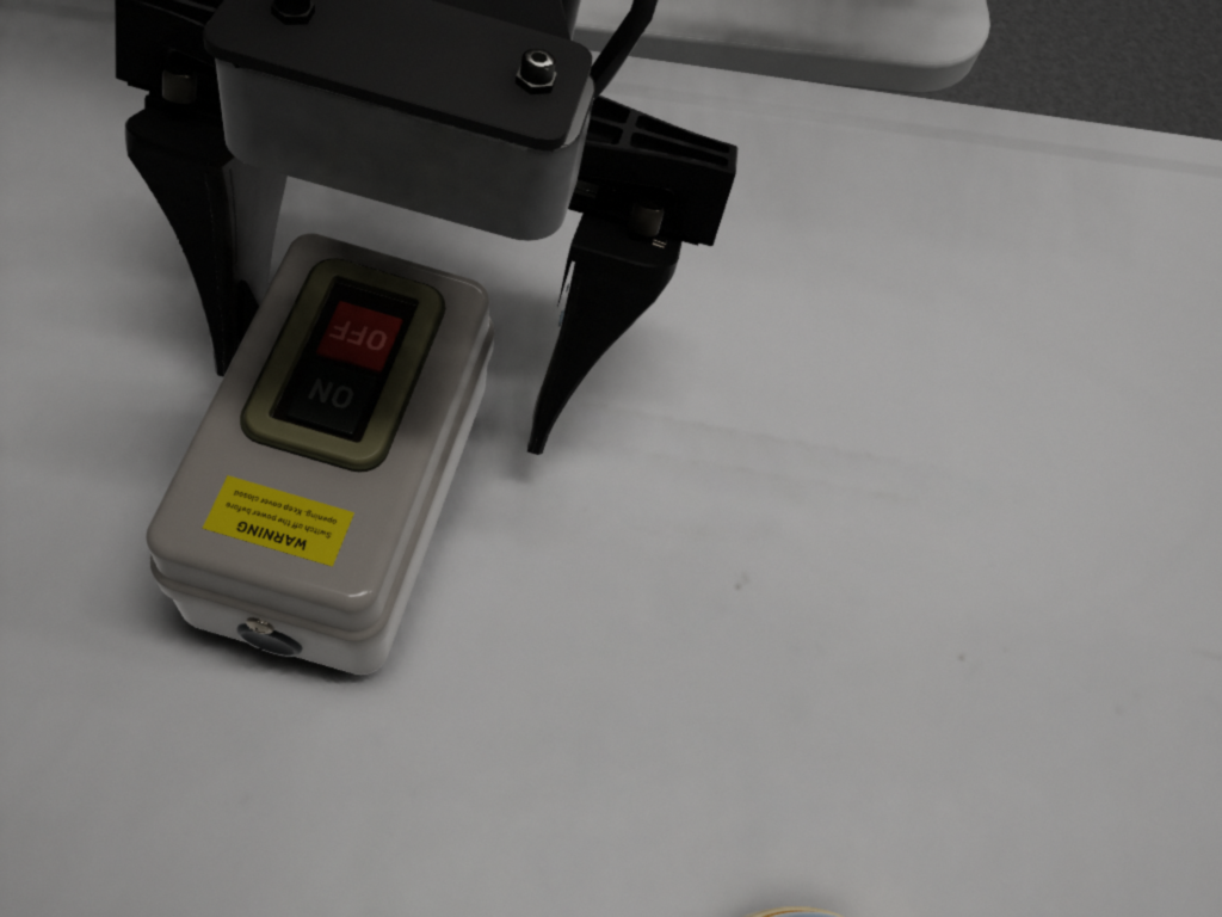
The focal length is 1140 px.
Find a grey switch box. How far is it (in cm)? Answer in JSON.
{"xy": [290, 552], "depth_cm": 24.9}
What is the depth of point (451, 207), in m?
0.190
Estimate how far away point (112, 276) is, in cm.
33.6
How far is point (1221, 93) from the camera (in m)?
1.620
